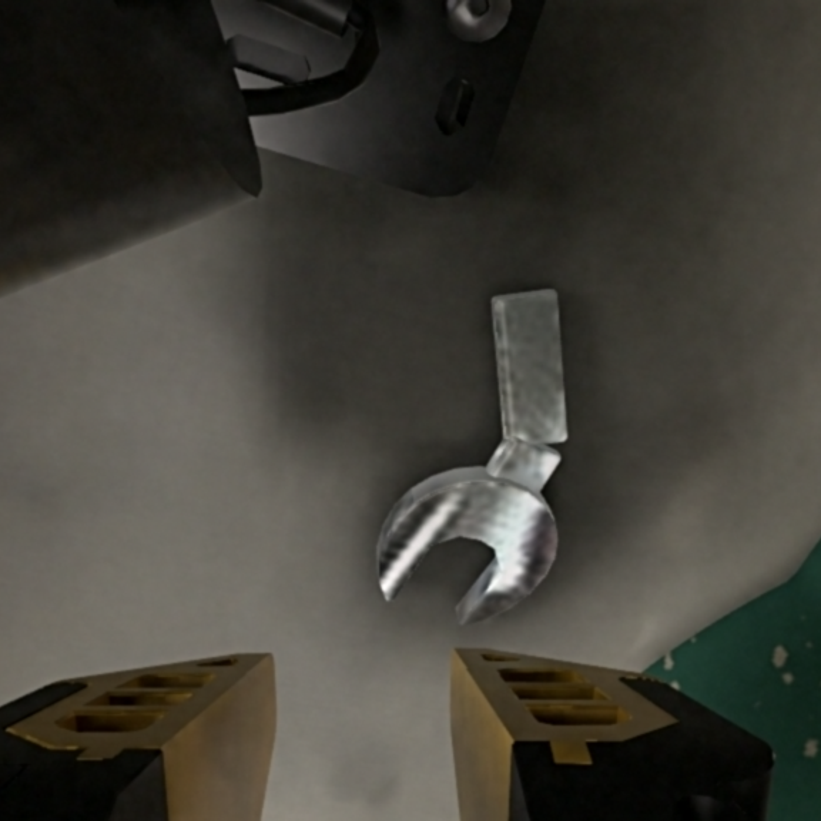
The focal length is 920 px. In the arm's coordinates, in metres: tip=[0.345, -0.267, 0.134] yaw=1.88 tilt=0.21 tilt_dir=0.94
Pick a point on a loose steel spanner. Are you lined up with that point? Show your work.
Loose steel spanner: at (412, 526)
Going straight down, the gripper lands at: (337, 464)
Error right in the picture ≈ 0.016 m
Error up in the picture ≈ -0.011 m
Picture right, in the arm's axes = (cos(yaw), sin(yaw)) = (cos(1.88), sin(1.88)) = (-0.304, 0.953)
Picture up, in the arm's axes = (-sin(yaw), cos(yaw)) = (-0.953, -0.304)
Move = error right · picture right + error up · picture up = 0.016 · (-0.304, 0.953) + (-0.011) · (-0.953, -0.304) = (0.006, 0.019) m
New position = tip + move = (0.345, -0.267) + (0.006, 0.019) = (0.351, -0.248) m
Length of the move = √(0.006² + 0.019²) = 0.01992 m
Lined up (within 0.02 m)? 0.01992 < 0.02, so yes
